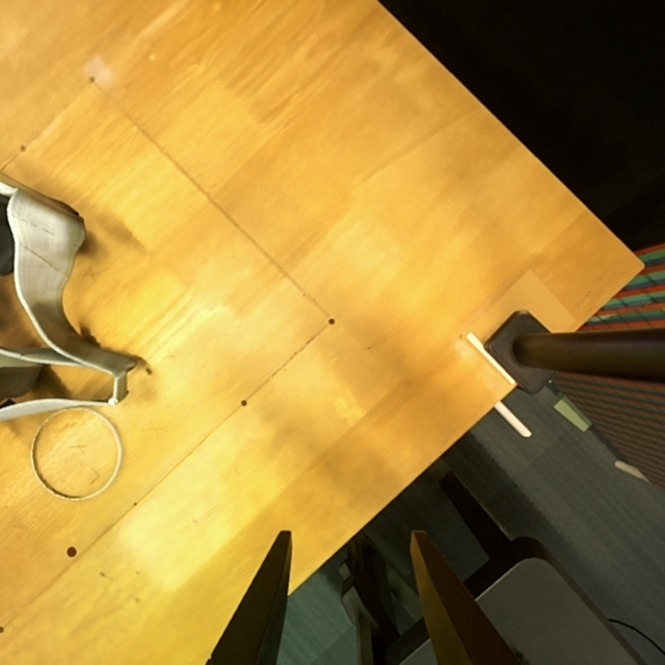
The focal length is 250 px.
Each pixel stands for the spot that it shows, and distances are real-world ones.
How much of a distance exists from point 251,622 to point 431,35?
1.600ft

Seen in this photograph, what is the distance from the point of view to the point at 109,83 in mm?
220

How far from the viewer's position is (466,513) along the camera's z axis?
756 millimetres

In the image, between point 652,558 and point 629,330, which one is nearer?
point 629,330

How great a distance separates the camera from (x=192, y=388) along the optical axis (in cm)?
21.2

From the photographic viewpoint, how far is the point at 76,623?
0.210 meters

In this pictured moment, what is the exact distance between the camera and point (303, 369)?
209mm

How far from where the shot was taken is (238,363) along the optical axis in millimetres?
211

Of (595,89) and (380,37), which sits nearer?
(380,37)

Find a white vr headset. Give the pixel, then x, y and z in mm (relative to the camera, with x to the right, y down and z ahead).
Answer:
(47, 263), at (-196, -47, 169)

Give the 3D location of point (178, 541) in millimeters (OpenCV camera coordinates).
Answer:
(-131, 178, 209)

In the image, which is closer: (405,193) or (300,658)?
(405,193)

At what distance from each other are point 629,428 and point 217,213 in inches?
48.12

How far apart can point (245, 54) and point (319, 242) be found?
0.180 m

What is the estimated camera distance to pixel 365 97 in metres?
0.213

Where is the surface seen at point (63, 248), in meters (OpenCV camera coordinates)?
(-0.184, -0.057, 0.169)

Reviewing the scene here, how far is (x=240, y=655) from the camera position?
0.056 metres

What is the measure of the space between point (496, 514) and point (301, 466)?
1.270m
